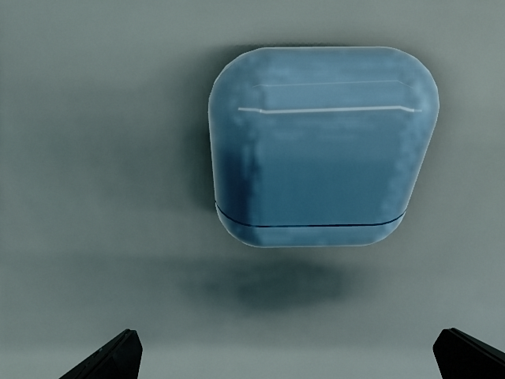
How far is the spot at (223, 81) in front of your fingers, counting only the gripper's forward direction? [cm] Just the number. 0.7
Along the approach direction, how far is the spot at (254, 54) past the fingertips? [cm] Just the number. 1.0
Estimate how far the spot at (283, 53) sits to the left or right of the gripper tips. [cm] Just the number. Count right as positive. -0.5
how much further forward from the jaw tips to the spot at (283, 53)
[cm] Just the number. 1.0
Side offset from my fingertips to the spot at (223, 81)? [cm] Just the number. Positive means right. -1.6
Side offset from my fingertips to the spot at (254, 54)? [cm] Just the number. Positive means right. -1.0
